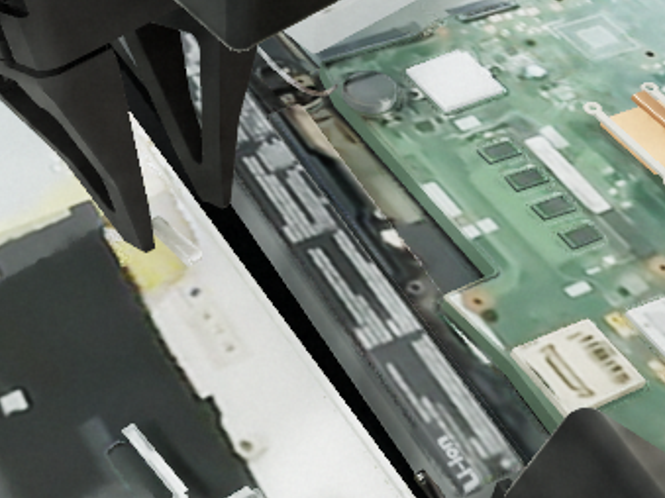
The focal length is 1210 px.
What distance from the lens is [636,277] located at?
378 mm

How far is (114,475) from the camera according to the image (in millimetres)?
328

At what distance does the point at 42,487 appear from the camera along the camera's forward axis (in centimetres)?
32.4

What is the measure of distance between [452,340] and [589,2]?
0.184 metres

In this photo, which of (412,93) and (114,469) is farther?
(412,93)

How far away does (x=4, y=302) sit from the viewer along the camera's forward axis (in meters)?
0.366

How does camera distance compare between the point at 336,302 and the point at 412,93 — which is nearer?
the point at 336,302

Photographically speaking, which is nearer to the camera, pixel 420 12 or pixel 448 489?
pixel 448 489

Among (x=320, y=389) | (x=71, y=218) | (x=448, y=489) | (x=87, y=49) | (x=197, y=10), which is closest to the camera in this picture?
(x=197, y=10)

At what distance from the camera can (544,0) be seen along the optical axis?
0.479 m

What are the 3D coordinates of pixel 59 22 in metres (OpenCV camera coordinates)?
(-0.067, -0.055, 0.293)

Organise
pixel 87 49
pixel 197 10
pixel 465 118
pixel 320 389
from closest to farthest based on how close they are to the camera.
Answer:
pixel 197 10
pixel 87 49
pixel 320 389
pixel 465 118

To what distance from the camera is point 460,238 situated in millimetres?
386

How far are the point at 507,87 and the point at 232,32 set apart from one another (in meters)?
0.212

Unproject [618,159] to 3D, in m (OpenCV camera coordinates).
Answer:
(0.096, -0.030, 0.417)

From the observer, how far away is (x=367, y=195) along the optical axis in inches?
15.65

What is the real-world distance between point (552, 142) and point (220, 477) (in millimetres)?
171

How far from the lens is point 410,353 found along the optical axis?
347 mm

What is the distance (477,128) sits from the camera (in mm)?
421

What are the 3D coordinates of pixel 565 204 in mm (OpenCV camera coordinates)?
(75, -14, 396)

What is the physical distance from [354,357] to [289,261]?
40 millimetres

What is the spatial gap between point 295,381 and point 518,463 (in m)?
0.068

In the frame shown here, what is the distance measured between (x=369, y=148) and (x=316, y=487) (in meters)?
0.137
